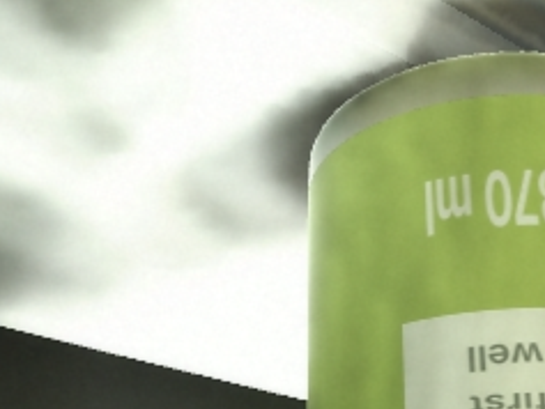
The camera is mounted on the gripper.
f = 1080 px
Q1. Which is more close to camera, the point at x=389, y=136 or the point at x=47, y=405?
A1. the point at x=389, y=136

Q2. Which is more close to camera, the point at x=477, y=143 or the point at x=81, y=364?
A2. the point at x=477, y=143

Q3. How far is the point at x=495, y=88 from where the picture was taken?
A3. around 16.4 cm

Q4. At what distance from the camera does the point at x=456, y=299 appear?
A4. around 15.0 cm

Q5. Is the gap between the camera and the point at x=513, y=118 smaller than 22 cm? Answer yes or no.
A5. yes

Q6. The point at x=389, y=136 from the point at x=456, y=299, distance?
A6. around 3.1 cm

